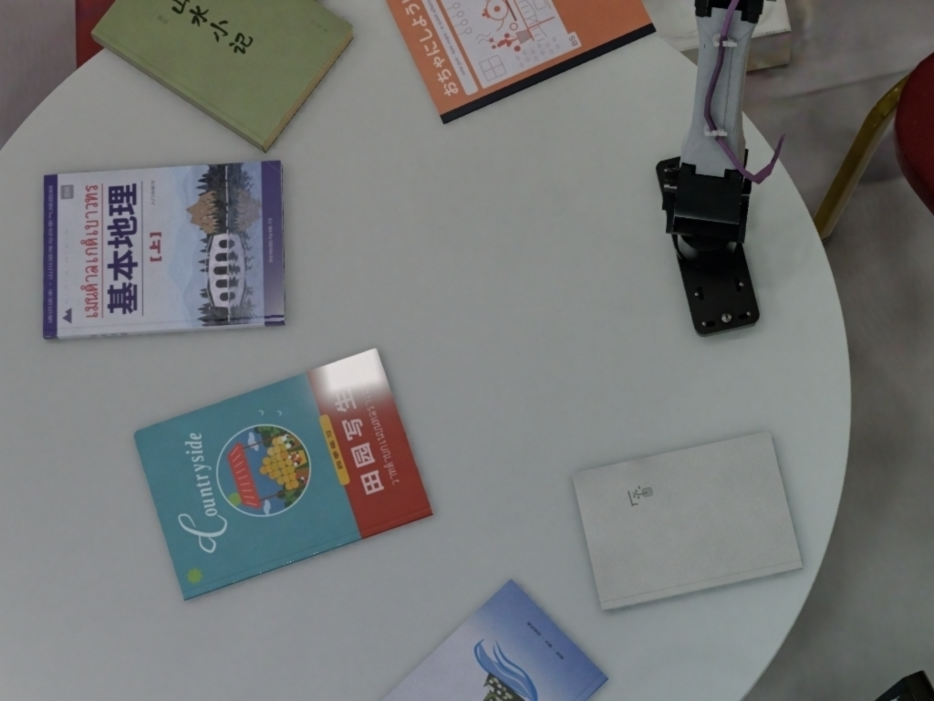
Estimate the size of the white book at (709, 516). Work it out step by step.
Actual span ≈ 20.9 cm
Edge pixels: (587, 542), (786, 500)
Span in the image = √((786 - 587)² + (542 - 500)²) = 203 px
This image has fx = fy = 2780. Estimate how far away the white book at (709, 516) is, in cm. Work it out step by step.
Distance from the camera = focal length × actual span / span in the image = 2780 × 20.9 / 203 = 286.2 cm
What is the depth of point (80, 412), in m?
2.965
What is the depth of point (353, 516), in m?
2.903
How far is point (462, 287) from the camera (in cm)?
297.3
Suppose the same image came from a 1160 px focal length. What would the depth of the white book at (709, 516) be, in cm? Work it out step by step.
Distance from the camera = focal length × actual span / span in the image = 1160 × 20.9 / 203 = 119.4 cm
